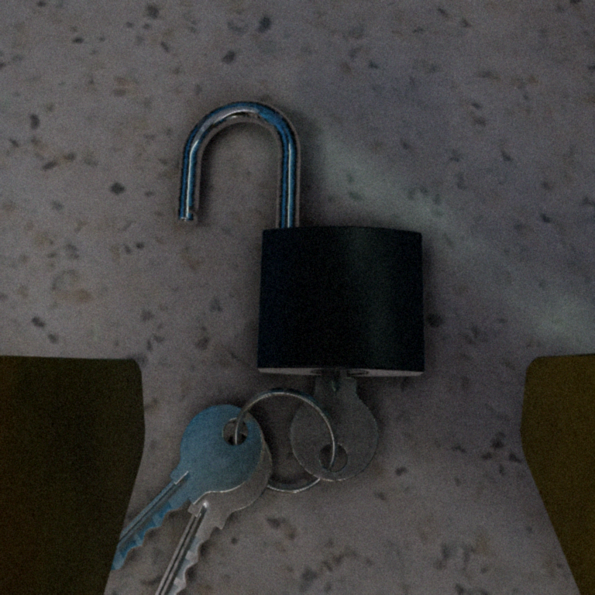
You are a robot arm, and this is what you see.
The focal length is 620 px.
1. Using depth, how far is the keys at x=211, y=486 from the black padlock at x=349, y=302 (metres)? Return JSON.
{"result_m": 0.043}
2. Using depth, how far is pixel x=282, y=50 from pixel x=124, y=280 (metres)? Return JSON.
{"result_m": 0.065}
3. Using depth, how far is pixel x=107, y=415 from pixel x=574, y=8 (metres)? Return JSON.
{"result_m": 0.141}
